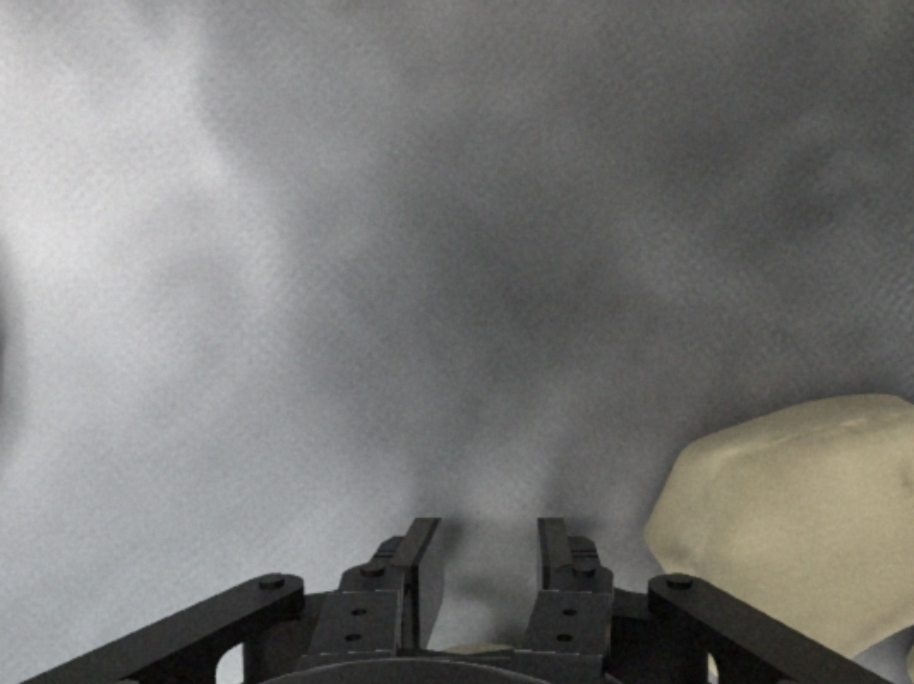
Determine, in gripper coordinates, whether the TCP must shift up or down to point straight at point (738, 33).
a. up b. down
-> a
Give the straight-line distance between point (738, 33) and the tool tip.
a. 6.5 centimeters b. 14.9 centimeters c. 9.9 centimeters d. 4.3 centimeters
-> b
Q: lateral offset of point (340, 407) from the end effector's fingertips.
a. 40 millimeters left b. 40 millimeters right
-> a
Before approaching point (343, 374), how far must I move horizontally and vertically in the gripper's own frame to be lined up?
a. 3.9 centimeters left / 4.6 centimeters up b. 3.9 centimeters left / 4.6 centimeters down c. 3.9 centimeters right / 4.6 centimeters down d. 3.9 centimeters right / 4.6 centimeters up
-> a
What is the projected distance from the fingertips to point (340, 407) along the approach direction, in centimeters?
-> 1.3 centimeters
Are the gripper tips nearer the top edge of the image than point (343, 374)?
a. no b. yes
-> a
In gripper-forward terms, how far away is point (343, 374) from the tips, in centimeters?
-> 1.3 centimeters
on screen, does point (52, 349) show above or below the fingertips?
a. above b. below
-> a
